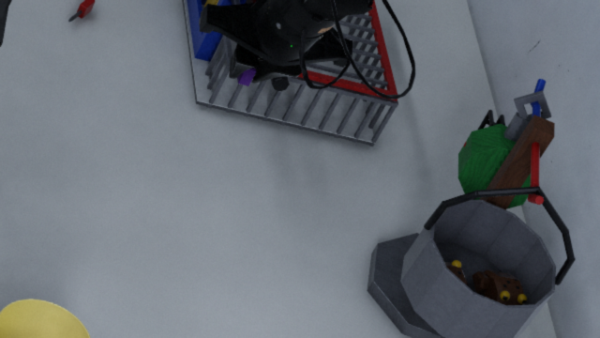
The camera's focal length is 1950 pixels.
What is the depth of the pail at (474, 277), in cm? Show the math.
True size ~ 15.2 cm
Edges: (434, 329), (541, 190)
Size in the image = sqrt((541 - 434)**2 + (329 - 190)**2) = 175 px
Depth = focal length * true size / size in the image = 1950 * 15.2 / 175 = 169.4 cm
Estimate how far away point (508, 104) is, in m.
2.086
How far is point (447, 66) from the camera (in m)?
2.130
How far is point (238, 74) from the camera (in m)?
1.803
